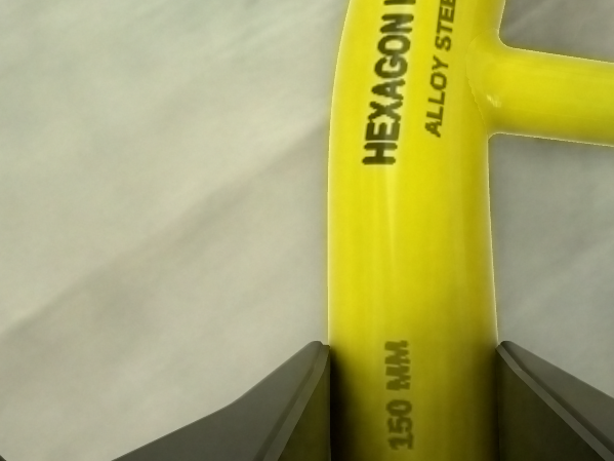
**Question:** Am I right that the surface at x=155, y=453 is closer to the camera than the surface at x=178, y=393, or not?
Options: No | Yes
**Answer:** Yes

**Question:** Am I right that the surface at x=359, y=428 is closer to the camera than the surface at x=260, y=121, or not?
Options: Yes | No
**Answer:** Yes

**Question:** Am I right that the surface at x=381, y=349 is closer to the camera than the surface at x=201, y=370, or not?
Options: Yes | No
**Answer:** Yes

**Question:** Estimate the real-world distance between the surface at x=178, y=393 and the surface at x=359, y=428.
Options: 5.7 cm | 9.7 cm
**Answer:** 5.7 cm

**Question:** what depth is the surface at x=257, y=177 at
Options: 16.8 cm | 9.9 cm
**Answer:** 16.8 cm

